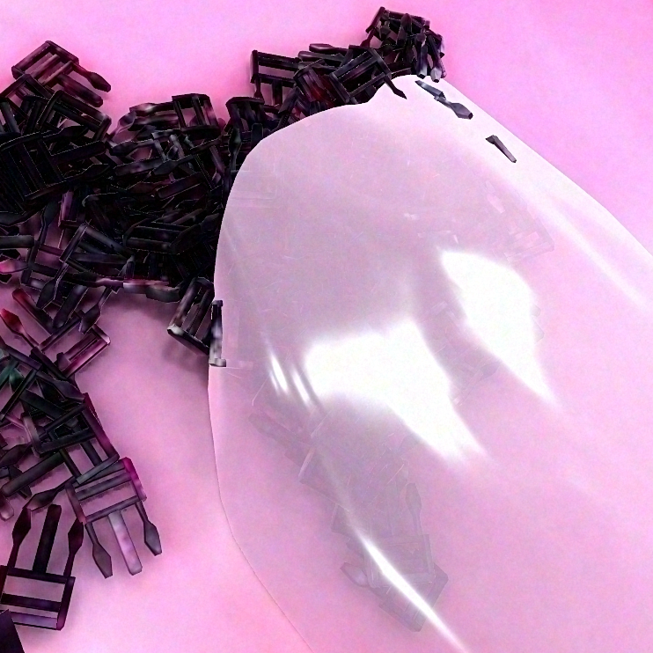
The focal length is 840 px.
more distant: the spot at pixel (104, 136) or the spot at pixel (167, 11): the spot at pixel (167, 11)
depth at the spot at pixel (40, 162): 309 millimeters
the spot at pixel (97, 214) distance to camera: 290 millimeters
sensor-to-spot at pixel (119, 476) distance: 272 millimeters
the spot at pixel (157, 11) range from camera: 366 millimeters
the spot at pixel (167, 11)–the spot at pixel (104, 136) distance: 87 millimeters
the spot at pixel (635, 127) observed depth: 419 millimeters
